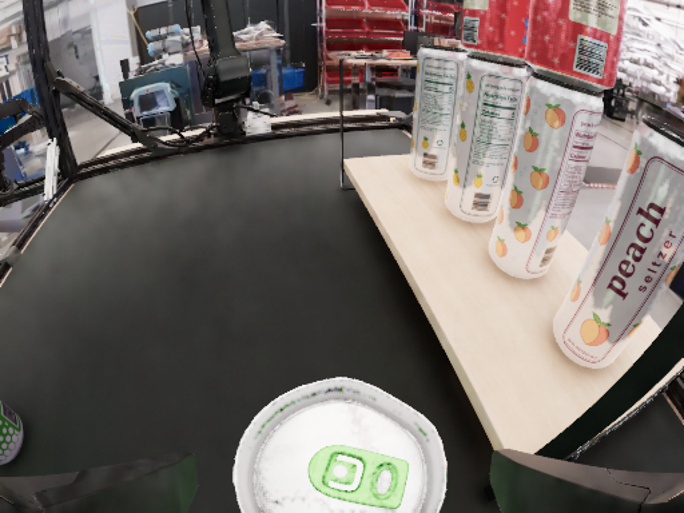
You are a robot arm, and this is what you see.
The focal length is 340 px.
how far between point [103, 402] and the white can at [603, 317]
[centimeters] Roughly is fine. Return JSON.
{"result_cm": 35}
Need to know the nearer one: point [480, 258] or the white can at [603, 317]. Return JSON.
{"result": "white can at [603, 317]"}
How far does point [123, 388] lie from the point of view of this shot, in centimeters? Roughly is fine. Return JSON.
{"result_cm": 22}
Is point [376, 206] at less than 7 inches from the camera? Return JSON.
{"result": false}
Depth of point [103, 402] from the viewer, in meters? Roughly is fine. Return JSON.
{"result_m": 0.21}
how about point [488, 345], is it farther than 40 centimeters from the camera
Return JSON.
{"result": false}
